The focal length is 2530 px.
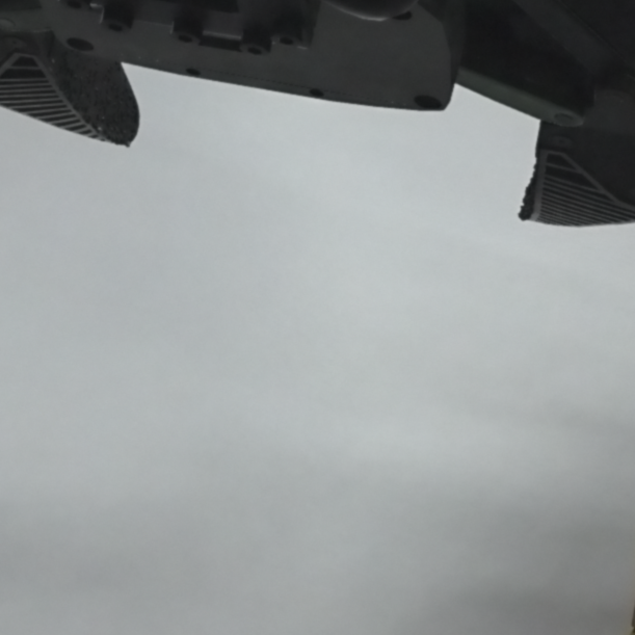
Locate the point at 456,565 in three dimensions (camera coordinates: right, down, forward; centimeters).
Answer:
(3.6, 6.5, 65.8)

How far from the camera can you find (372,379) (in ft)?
2.47

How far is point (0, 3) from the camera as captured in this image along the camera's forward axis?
51.4 centimetres

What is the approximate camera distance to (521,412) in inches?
29.28

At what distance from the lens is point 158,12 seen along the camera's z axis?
417mm

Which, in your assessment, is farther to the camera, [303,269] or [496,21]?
[303,269]

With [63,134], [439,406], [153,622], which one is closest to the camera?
[153,622]

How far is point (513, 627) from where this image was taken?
2.080ft

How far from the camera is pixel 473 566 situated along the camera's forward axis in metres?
0.66

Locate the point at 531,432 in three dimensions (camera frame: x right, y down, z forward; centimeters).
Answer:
(6.2, 3.3, 73.2)

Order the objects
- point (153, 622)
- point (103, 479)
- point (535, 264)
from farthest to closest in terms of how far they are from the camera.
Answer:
point (535, 264)
point (103, 479)
point (153, 622)

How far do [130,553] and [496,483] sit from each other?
11.3 cm

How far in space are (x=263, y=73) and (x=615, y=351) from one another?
13.00 inches

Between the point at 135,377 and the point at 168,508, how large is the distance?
7.7 centimetres

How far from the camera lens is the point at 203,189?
34.42 inches

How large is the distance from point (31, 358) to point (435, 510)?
136 mm

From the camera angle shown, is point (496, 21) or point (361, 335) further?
point (361, 335)

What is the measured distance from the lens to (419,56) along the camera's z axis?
459 millimetres

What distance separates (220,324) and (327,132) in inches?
7.04

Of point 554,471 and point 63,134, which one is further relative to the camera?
point 63,134

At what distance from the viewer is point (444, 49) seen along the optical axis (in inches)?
17.87

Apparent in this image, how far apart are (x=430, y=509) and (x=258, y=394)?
0.08 meters

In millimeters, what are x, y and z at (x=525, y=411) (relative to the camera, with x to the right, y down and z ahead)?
(61, 28, 745)
